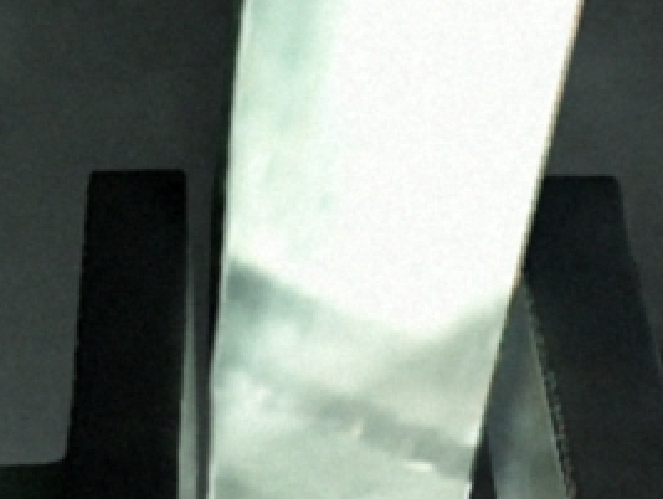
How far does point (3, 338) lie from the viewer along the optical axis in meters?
0.161

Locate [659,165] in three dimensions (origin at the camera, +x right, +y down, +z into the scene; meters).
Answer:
(0.029, -0.008, 0.145)

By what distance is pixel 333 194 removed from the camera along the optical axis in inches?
4.07

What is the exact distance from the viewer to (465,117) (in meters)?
0.099

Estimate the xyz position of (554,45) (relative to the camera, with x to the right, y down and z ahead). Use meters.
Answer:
(0.013, -0.012, 0.096)

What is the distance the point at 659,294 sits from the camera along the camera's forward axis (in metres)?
0.156

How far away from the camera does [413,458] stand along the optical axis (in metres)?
0.122

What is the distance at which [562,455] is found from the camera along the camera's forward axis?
98 millimetres

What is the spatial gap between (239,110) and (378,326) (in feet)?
0.070

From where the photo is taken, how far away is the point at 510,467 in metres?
0.118

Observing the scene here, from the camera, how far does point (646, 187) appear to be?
14.7 centimetres

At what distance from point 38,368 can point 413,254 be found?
68mm

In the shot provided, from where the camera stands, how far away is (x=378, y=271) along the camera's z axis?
10.8 cm

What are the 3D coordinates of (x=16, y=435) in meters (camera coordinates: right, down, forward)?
(-0.033, 0.020, 0.171)
